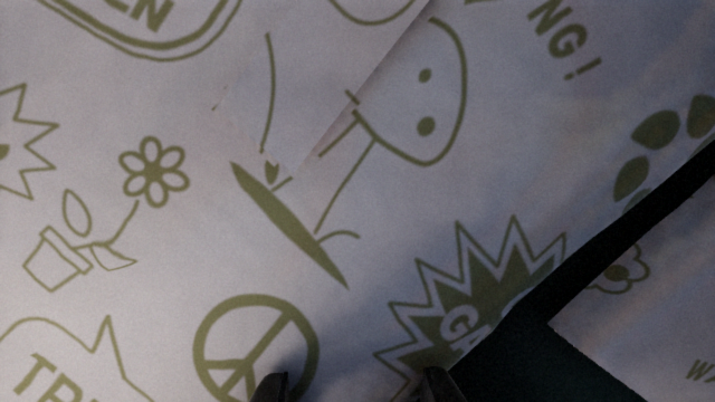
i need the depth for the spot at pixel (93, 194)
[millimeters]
Roughly 91mm from the viewpoint.

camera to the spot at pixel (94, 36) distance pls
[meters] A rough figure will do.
Roughly 0.08m from the viewpoint.

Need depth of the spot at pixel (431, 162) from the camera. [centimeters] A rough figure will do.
The camera is 9cm from the spot at pixel (431, 162).

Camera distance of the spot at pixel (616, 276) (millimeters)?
Approximately 104mm.

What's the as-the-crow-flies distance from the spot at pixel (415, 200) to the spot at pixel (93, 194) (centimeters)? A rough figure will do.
7cm or so.

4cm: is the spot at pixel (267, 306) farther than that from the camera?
Yes.

